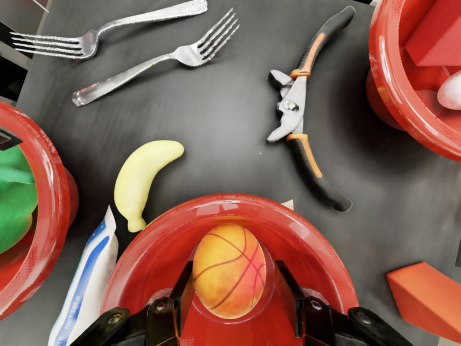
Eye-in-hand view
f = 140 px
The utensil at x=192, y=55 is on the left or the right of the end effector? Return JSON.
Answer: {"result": "left"}
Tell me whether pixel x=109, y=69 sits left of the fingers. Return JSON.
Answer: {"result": true}
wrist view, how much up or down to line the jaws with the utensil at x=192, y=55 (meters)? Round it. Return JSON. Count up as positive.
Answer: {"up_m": 0.21}
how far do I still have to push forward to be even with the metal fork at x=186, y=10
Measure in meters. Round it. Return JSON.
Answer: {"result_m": 0.02}
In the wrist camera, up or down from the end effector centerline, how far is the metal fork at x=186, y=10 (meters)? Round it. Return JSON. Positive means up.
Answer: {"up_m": 0.26}
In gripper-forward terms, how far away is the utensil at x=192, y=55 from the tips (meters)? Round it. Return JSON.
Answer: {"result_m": 0.02}
